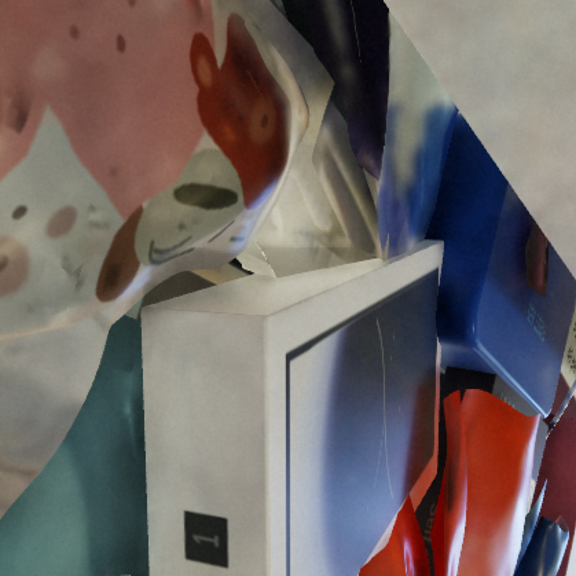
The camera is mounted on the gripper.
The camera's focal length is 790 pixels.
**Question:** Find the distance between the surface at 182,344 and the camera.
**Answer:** Around 162 mm

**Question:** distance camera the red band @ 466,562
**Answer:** Around 290 mm

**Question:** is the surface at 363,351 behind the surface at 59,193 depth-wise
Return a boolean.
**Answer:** True

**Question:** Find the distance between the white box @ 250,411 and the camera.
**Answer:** Around 158 mm

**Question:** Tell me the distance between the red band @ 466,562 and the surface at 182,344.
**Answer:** Around 179 mm

